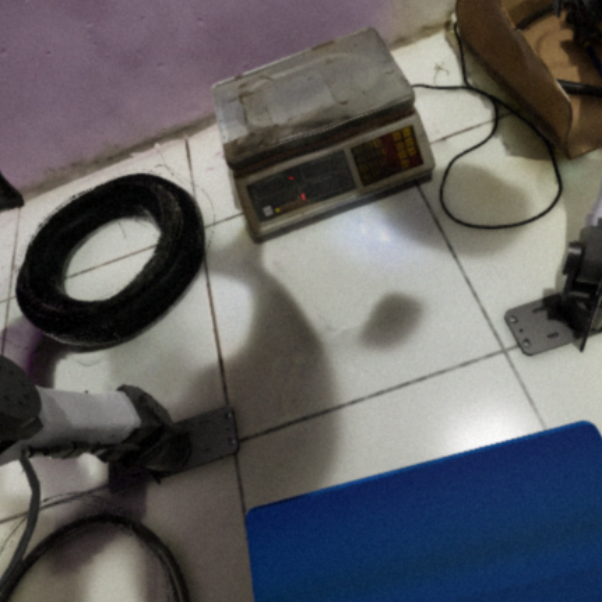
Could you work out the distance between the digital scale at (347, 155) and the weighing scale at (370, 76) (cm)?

14.8

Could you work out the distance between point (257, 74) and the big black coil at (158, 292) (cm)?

44.8

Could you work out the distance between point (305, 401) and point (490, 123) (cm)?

59.8

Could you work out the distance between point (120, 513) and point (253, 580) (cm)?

35.5

